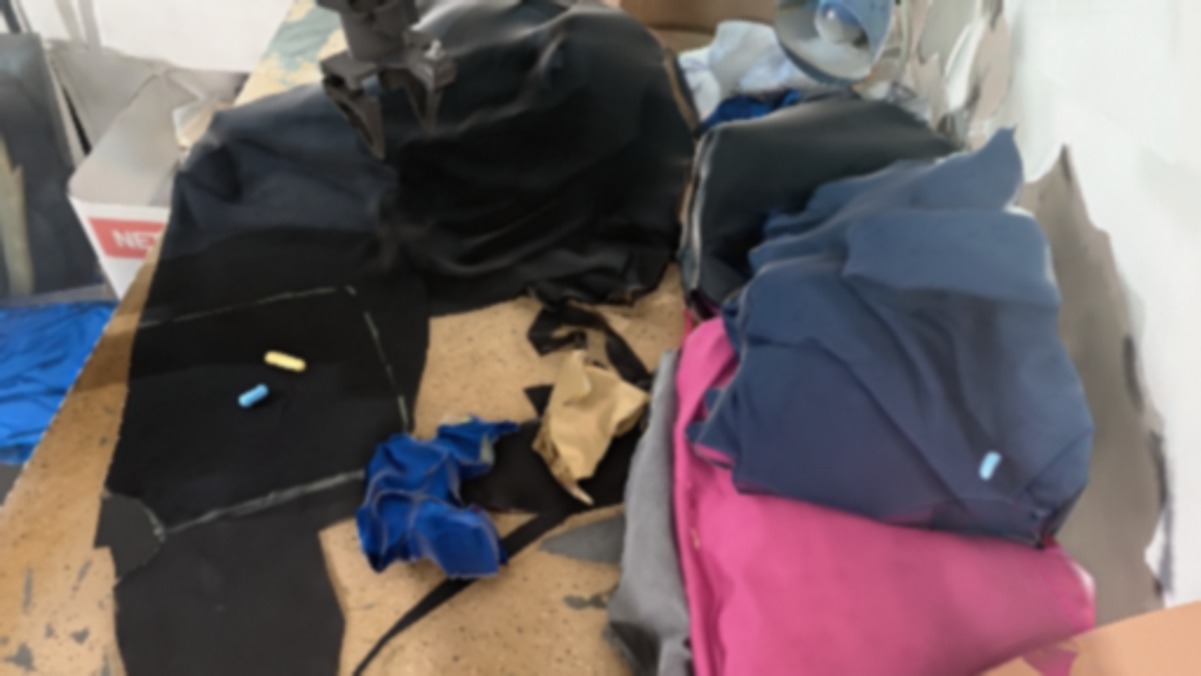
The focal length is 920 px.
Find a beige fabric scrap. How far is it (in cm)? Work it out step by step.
Position in the image: (580, 390)
Opposite edges: (553, 472), (612, 373)
Size in pixels = √((612 − 553)² + (472 − 373)²) = 115 px
Real size ≈ 10.5 cm
Distance = focal length × real size ÷ size in pixels = 920 × 10.5 ÷ 115 = 84.0 cm
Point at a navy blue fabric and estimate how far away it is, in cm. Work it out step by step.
Position in the image: (988, 364)
Opposite edges: (708, 415), (1055, 329)
Size in pixels = √((1055 − 708)² + (415 − 329)²) = 357 px
Real size ≈ 25.8 cm
Distance = focal length × real size ÷ size in pixels = 920 × 25.8 ÷ 357 = 66.5 cm
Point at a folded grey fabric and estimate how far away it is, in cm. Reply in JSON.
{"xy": [665, 559], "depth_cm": 68.4}
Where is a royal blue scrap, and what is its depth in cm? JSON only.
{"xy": [425, 515], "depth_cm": 70.4}
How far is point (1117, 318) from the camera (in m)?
0.727
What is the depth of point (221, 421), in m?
0.851
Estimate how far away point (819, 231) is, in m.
0.825
